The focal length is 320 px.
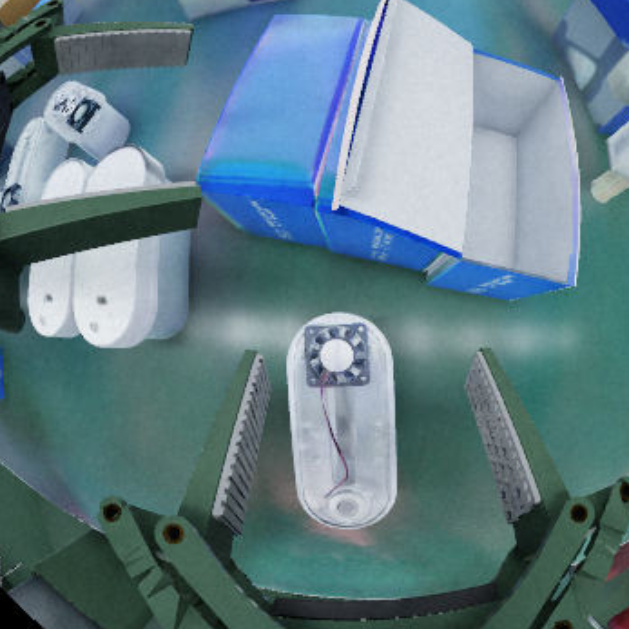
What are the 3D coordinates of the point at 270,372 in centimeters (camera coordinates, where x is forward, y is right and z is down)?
(27.8, -3.8, 5.1)

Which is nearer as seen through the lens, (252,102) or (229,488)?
(229,488)

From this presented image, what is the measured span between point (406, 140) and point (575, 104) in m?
0.331

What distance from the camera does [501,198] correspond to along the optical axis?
0.830 ft

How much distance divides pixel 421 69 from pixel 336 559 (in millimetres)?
412

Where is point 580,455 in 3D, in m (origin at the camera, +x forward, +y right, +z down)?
(0.233, 0.265, 0.160)

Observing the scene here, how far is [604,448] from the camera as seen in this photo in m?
0.228

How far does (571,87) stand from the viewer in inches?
9.48

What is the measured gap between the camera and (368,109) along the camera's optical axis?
0.123 metres

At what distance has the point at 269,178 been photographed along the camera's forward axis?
17.9 cm

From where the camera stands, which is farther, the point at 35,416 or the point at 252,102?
the point at 35,416

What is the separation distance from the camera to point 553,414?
241mm

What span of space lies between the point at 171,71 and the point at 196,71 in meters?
0.045

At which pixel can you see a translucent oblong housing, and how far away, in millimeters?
(363, 365), 199 millimeters

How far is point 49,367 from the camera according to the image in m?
0.318

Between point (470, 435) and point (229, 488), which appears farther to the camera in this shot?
point (470, 435)

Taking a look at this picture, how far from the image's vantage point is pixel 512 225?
0.823 ft

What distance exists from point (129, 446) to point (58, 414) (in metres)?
0.126
